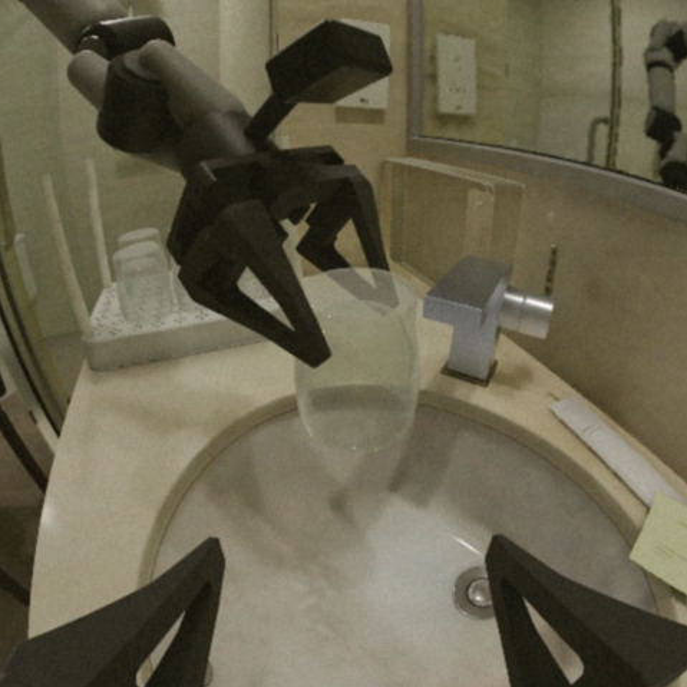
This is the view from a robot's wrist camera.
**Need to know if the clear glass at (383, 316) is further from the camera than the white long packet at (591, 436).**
No.

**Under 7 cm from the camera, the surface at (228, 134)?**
No.

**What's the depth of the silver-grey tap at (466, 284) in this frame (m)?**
About 0.279 m.

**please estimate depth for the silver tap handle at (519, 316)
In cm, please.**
About 32.4 cm.

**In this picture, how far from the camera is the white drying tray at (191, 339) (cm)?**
About 42.2 cm.

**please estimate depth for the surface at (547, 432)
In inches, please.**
About 12.4 in.

